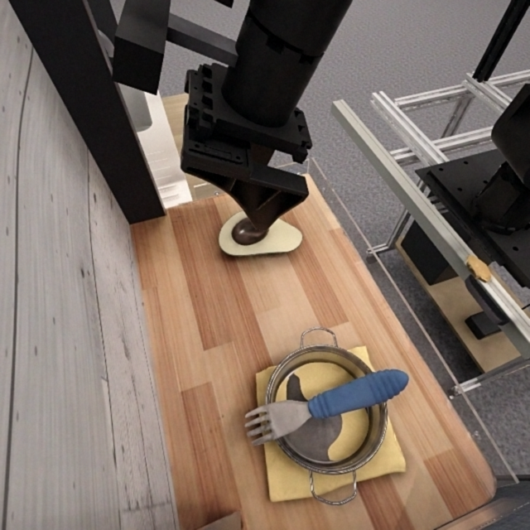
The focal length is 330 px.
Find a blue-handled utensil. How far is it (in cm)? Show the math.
Position in the image: (380, 381)
Edges: (264, 424), (408, 375)
Span in the image = sqrt((408 - 264)^2 + (424 - 375)^2) = 152 px
Physical span: about 12.0 cm
Depth = focal length * physical span / span in the image = 330 * 12.0 / 152 = 26.1 cm
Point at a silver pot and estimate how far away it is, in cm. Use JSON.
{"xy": [304, 451], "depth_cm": 27.7}
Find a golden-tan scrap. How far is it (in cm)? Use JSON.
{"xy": [479, 271], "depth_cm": 37.2}
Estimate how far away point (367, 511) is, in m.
0.26
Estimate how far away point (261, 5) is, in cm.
19.4
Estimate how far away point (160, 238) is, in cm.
40.9
